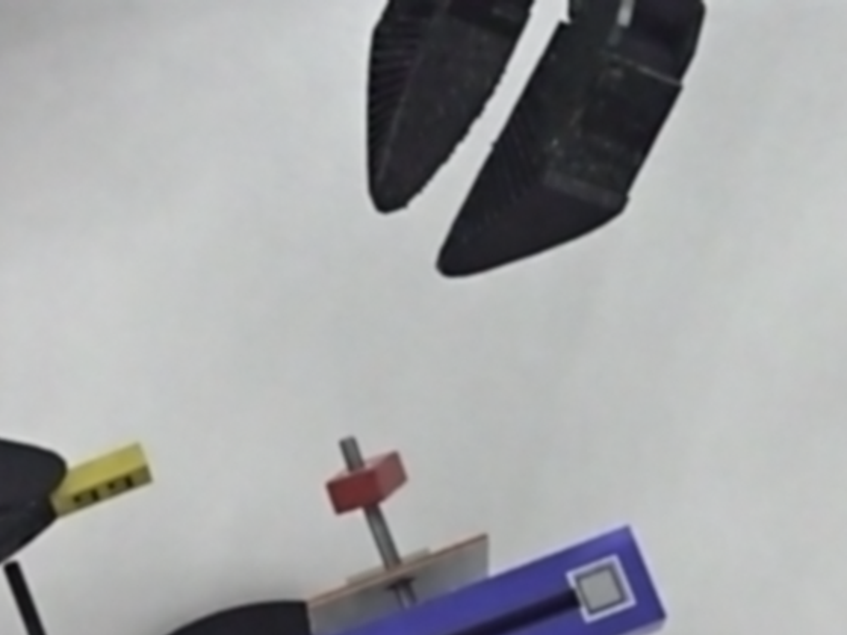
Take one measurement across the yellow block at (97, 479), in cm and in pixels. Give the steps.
True size: about 2.8 cm
Edges: (51, 498), (146, 461)
Apparent size = sqrt((146 - 51)^2 + (498 - 461)^2) = 102 px
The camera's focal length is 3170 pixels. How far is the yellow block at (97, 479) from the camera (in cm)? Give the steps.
Depth = focal length * true size / apparent size = 3170 * 2.8 / 102 = 87.0 cm
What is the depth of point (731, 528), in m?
1.046
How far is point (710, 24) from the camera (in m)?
1.088
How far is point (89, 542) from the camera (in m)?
1.038
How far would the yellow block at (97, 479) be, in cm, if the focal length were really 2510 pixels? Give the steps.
Depth = focal length * true size / apparent size = 2510 * 2.8 / 102 = 68.9 cm
